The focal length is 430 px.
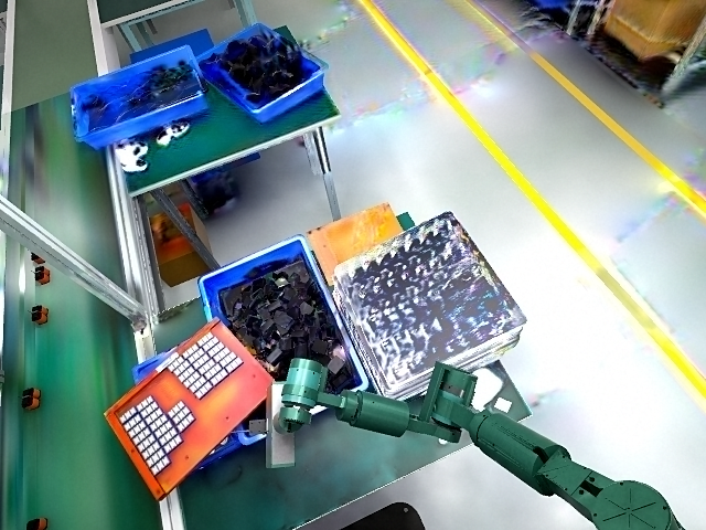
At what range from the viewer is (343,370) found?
1.123 meters

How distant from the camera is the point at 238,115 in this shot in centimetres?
177.9

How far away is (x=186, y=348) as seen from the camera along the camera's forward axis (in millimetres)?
1091

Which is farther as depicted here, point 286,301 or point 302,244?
point 302,244

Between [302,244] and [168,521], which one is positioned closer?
[168,521]

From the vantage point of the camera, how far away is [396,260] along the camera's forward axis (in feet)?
3.549

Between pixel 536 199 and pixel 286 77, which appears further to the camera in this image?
pixel 536 199

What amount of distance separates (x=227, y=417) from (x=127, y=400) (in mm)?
261

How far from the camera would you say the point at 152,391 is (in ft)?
3.454

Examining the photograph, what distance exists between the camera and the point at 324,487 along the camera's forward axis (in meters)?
1.043

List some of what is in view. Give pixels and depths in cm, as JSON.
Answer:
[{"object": "orange tray", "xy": [220, 407], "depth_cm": 101.4}, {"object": "white work glove", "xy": [124, 149], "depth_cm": 171.8}, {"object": "large blue bin", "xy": [254, 265], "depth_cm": 131.9}, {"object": "clear plastic tray", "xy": [372, 356], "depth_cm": 97.4}]

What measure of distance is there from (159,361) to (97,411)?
278 mm

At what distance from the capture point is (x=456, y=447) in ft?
3.463

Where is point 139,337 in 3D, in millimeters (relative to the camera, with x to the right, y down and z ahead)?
(-650, 220, 1296)

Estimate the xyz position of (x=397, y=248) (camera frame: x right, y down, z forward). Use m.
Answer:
(0.115, -0.041, 1.098)

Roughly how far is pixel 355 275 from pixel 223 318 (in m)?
0.464

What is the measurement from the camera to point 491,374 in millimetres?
1121

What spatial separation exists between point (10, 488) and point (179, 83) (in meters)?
1.566
